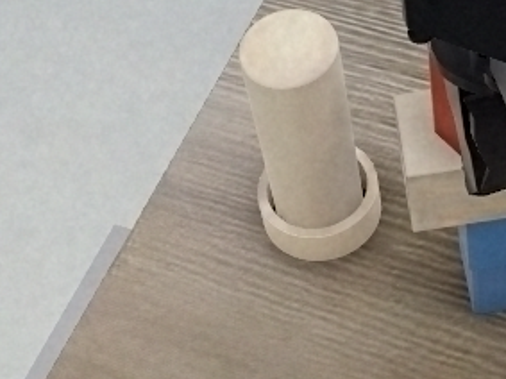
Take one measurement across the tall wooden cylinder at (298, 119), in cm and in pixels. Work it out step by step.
Physical size: about 2.9 cm
Endpoints: (255, 128), (348, 110)
Size in pixels = sqrt((348 - 255)^2 + (128 - 110)^2) = 95 px
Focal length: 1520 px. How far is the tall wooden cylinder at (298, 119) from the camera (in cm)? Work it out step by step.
Depth = focal length * physical size / size in pixels = 1520 * 2.9 / 95 = 46.4 cm
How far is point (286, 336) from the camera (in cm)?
50.2
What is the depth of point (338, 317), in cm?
50.2
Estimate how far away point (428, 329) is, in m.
0.492
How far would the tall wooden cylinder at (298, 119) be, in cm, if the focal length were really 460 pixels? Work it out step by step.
Depth = focal length * physical size / size in pixels = 460 * 2.9 / 95 = 14.0 cm
